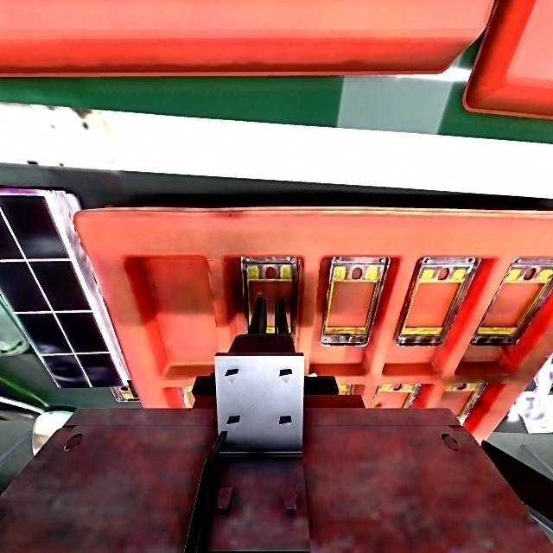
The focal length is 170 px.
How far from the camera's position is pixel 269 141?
152 mm

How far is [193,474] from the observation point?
2.13 inches

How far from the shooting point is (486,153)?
0.157 meters

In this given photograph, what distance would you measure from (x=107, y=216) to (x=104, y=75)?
0.127 metres

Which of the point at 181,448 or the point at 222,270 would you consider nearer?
the point at 181,448

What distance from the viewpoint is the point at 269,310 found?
167 millimetres

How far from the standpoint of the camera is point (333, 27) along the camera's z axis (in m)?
0.114

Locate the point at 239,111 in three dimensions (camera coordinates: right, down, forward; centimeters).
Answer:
(-3.2, -14.5, 15.3)

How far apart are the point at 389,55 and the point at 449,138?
84 millimetres

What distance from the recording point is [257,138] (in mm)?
151

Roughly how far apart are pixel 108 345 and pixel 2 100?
246 millimetres

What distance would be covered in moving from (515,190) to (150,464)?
1.075ft

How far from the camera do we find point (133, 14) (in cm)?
11.2

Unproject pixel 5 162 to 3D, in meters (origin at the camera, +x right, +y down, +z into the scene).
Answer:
(-0.244, -0.103, 0.156)

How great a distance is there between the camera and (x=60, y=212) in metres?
0.162

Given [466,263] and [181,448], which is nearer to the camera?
[181,448]

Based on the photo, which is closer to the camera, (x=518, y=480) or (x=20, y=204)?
(x=518, y=480)
